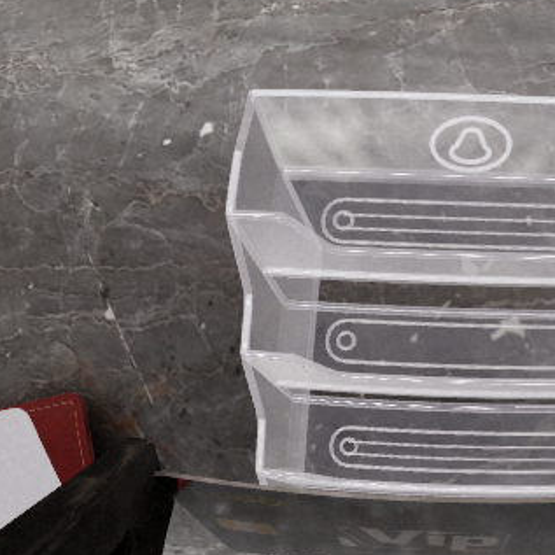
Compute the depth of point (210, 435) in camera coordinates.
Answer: The distance between the lens and point (210, 435) is 221 millimeters.
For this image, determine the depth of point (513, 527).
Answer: The scene depth at point (513, 527) is 103 millimeters.
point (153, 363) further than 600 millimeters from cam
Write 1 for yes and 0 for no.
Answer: 0
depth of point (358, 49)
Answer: The range from the camera to point (358, 49) is 250 millimeters.
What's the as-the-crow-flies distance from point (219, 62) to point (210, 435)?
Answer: From point (219, 62) to point (210, 435) it is 144 millimeters.
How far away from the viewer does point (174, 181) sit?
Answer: The distance from the camera to point (174, 181) comes out to 251 millimeters.
